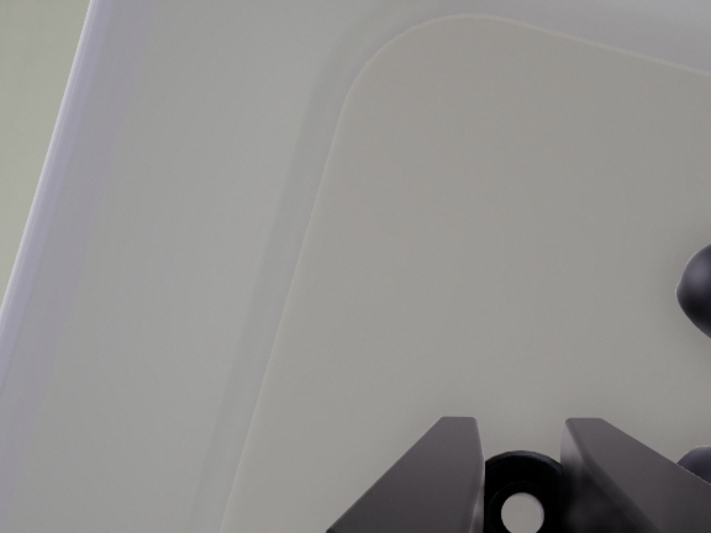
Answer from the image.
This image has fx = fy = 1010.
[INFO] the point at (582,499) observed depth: 0.09m.
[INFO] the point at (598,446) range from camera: 0.10m.
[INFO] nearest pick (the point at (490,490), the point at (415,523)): The point at (415,523).
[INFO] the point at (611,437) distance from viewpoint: 0.10m.
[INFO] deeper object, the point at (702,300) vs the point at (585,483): The point at (702,300).
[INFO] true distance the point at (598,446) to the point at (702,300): 0.03m.
